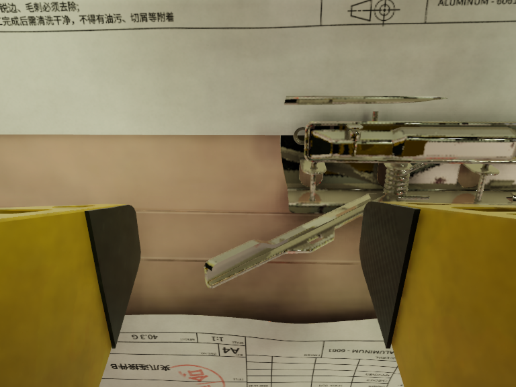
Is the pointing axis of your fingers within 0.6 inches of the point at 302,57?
no
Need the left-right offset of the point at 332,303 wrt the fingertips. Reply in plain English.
The lateral shift required before the jaws line up with the point at 332,303 is 1.2 inches to the right.
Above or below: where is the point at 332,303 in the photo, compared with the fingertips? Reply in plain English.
The point at 332,303 appears below the fingertips in the photo.
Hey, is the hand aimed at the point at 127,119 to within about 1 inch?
no
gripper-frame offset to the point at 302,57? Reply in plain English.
In the end effector's own frame, reaching the point at 302,57 takes a move of 0.6 inches to the right, 1.4 inches up and 1.3 inches forward.
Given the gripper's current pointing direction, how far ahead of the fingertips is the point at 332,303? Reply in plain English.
Counting only the direction the gripper points, the point at 332,303 is ahead of the jaw tips by 1.3 inches.
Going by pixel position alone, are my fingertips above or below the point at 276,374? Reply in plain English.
In the picture, the fingertips are above the point at 276,374.
